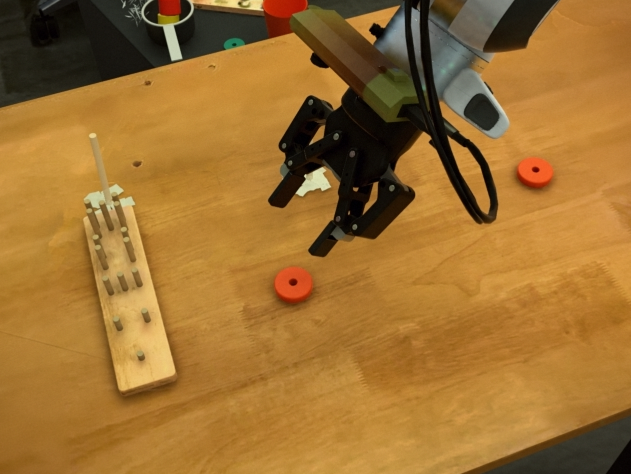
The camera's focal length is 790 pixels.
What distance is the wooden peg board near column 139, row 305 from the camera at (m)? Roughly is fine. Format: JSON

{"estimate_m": 0.75}

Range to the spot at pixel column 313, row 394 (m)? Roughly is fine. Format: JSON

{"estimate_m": 0.70}

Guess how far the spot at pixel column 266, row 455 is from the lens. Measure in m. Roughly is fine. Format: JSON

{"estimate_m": 0.67}

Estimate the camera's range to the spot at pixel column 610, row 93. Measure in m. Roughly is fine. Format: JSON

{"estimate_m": 0.93}

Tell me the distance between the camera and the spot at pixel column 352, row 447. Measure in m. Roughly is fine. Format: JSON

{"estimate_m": 0.67}

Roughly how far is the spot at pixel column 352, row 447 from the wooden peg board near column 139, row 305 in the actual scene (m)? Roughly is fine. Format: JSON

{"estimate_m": 0.24}

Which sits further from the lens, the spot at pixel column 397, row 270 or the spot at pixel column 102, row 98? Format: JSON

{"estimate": "spot at pixel column 102, row 98"}

